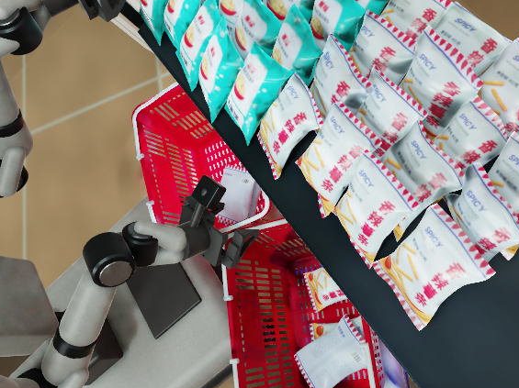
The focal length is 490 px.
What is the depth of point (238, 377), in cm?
87.5
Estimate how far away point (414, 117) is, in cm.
63.6
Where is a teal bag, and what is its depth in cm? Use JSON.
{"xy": [218, 57], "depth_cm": 77.2}
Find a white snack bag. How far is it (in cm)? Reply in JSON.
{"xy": [315, 356], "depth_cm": 96.4}
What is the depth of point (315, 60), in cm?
70.7
